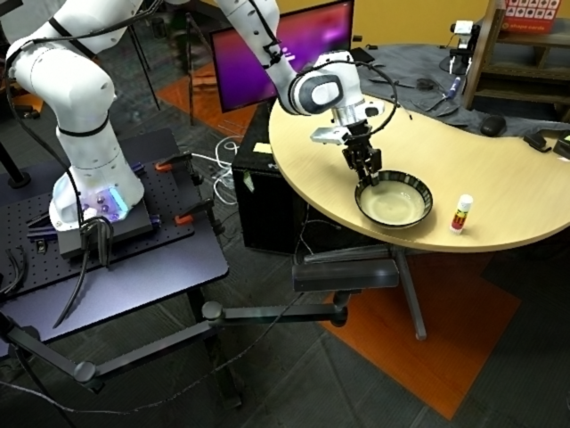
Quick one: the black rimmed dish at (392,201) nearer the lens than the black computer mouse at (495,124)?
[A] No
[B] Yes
B
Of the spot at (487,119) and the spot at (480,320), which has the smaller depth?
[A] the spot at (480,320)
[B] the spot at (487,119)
B
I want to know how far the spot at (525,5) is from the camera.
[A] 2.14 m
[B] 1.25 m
B
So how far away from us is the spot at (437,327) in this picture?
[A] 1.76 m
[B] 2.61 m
A
